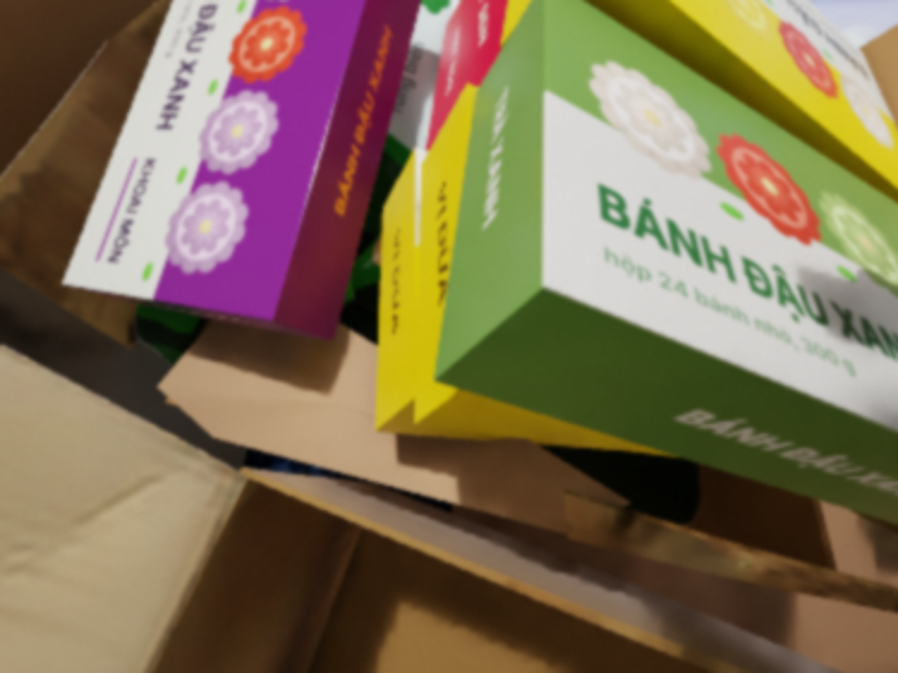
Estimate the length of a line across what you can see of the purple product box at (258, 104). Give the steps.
True size ≈ 14.2 cm
Opposite edges: (144, 75), (385, 137)
Apparent size = sqrt((385 - 144)^2 + (137 - 75)^2) = 249 px
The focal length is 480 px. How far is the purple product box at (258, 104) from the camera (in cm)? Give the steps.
Distance from the camera = focal length * true size / apparent size = 480 * 14.2 / 249 = 27.4 cm
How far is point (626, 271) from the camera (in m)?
0.102
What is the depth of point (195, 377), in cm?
26.8
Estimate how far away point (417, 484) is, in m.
0.242
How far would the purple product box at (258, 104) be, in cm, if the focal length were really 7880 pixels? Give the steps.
Distance from the camera = focal length * true size / apparent size = 7880 * 14.2 / 249 = 449.4 cm
